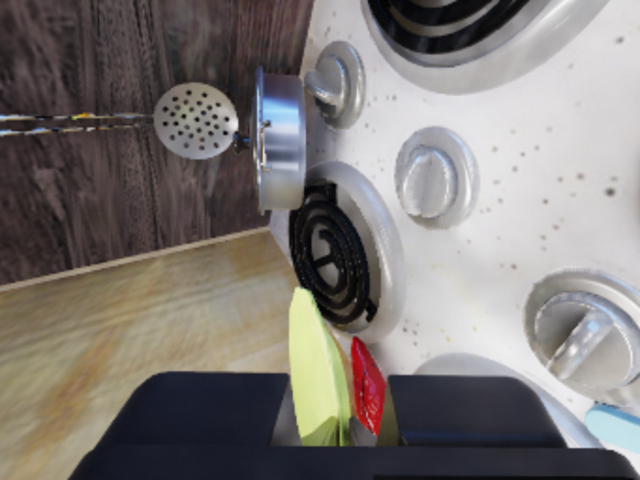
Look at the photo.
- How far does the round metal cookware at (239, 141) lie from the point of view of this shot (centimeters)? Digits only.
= 23.9
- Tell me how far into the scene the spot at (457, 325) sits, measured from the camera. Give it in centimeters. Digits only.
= 19.6
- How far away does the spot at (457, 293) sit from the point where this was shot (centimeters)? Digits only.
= 19.1
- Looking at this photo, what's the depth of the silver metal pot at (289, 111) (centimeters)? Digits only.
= 20.6
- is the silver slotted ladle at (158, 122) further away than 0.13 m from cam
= Yes
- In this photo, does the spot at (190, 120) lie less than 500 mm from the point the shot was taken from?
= Yes
